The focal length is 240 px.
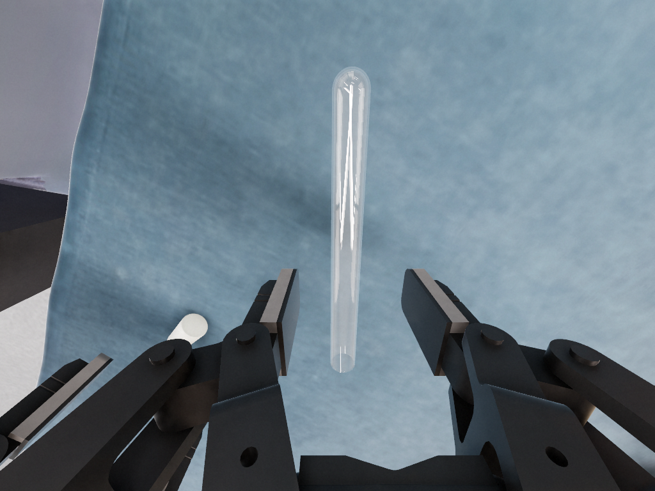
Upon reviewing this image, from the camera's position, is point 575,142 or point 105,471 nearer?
point 105,471

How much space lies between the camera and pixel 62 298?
0.593ft

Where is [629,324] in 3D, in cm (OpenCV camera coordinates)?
(23.9, 6.3, 18.7)

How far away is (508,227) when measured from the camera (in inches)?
6.20

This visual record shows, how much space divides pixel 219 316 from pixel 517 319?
0.771 ft

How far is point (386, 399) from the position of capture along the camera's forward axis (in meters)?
0.220

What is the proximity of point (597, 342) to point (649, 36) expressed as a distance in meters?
0.208

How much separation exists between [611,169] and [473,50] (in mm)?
113

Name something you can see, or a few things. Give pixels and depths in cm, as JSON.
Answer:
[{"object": "glass test tube", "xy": [343, 266], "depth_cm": 14.7}, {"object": "white stopper", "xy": [199, 327], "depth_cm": 17.8}]

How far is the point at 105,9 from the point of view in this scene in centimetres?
11.7

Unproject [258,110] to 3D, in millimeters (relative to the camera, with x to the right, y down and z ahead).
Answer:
(-39, -76, 133)

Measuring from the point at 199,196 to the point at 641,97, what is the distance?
260 mm

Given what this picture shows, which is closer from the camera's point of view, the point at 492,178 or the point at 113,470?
the point at 113,470

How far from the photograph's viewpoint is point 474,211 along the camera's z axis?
0.505ft

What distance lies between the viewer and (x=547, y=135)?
0.137 meters

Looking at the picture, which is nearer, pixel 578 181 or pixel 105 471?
pixel 105 471

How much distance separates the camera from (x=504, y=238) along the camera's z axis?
0.161 m

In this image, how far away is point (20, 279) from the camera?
32.1 cm
